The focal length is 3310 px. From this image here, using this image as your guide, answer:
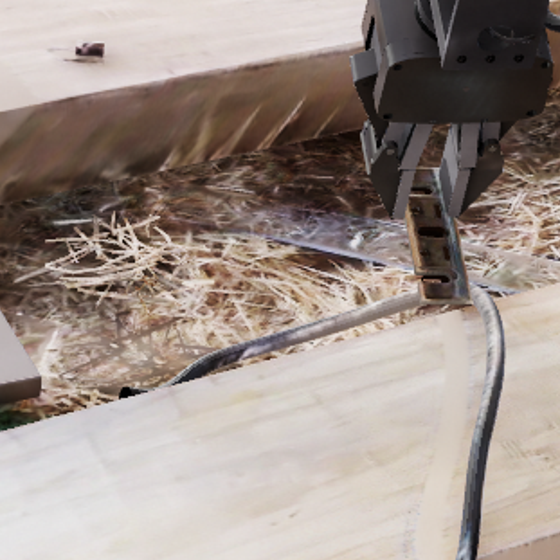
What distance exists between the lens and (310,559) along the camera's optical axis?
149.5cm

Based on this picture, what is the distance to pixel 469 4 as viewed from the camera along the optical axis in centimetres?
143.4

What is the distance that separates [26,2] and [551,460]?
466 mm

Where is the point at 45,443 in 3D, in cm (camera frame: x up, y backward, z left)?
(-7.6, -154.7, 10.9)

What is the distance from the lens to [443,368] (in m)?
1.623

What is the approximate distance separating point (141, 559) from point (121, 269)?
0.317m

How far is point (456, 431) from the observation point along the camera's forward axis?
1.581 meters

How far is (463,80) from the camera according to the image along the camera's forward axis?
1509 millimetres

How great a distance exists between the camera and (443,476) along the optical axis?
5.092 feet

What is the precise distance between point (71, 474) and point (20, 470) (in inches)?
0.91

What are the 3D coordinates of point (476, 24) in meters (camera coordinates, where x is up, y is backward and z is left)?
(0.112, -1.446, -0.086)

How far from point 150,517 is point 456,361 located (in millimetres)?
200

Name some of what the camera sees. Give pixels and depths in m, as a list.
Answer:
- dark slotted plate [425,245]: 1.597 m

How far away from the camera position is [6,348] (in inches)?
66.59

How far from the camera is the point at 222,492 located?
152.9 centimetres
